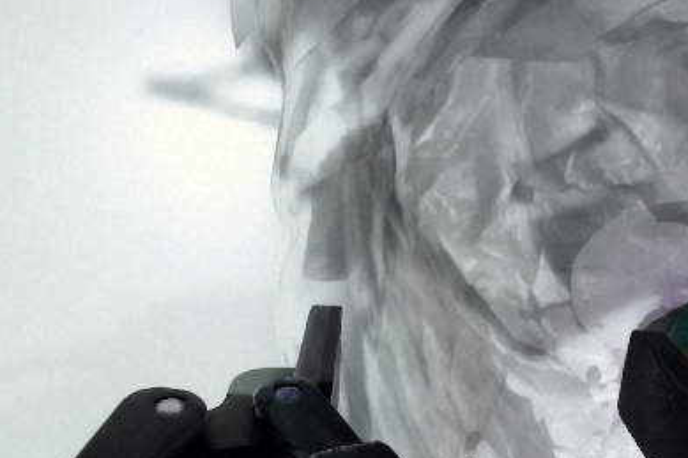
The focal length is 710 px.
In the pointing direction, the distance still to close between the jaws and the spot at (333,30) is 51 mm.
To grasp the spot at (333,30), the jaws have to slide left.
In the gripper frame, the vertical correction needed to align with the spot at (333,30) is 70 mm up.
